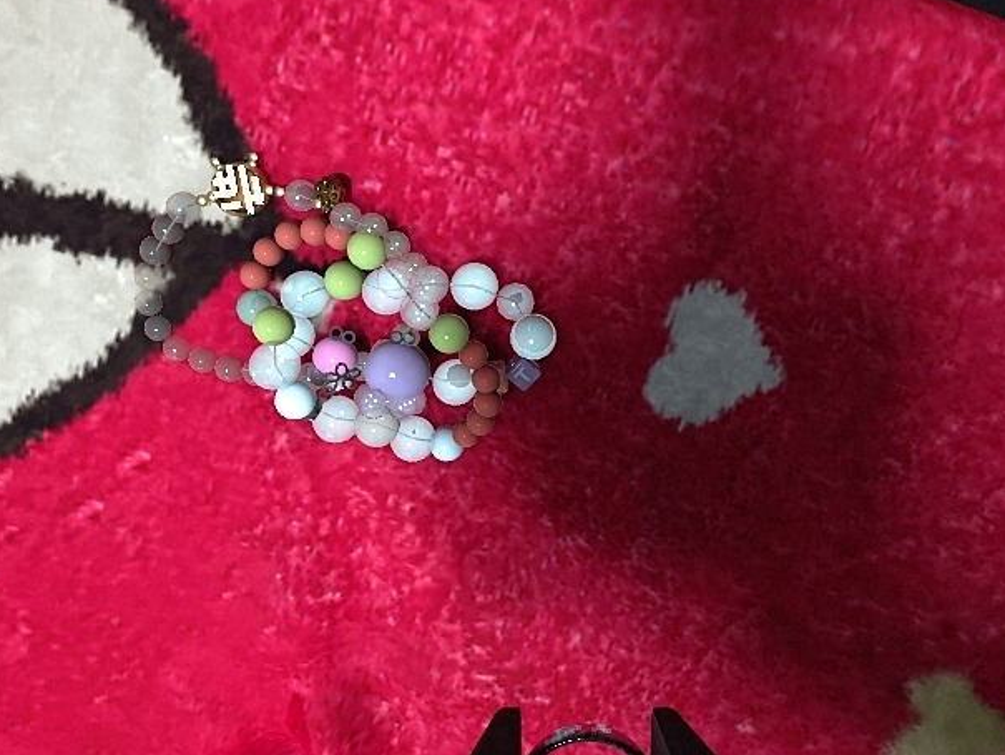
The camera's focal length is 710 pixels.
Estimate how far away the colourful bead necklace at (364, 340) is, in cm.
14.5
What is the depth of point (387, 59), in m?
0.141
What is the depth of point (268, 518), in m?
0.157
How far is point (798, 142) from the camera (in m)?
0.144
